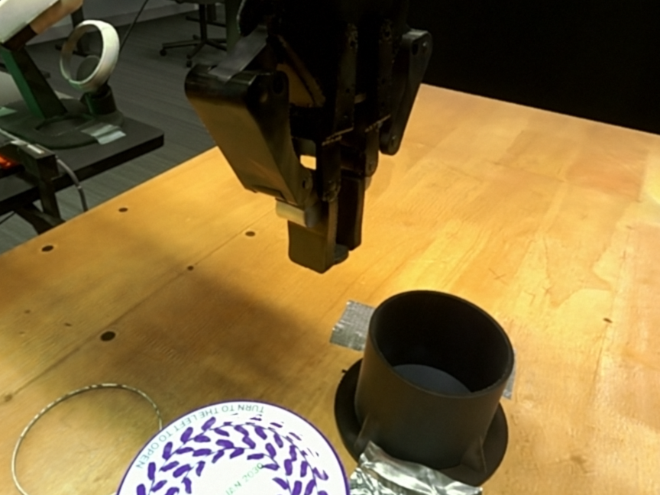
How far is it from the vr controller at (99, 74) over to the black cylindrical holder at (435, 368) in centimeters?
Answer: 54.1 cm.
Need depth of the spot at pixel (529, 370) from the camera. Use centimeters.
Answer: 37.1 cm.
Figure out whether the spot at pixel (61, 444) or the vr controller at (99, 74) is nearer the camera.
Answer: The spot at pixel (61, 444).
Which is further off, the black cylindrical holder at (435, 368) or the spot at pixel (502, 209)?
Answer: The spot at pixel (502, 209).
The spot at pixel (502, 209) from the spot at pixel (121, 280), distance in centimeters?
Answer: 37.1 cm.
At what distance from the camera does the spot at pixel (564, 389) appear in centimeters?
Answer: 36.0 cm.
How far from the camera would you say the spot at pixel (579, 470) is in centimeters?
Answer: 31.2 cm.
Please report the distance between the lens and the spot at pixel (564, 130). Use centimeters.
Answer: 73.5 cm.
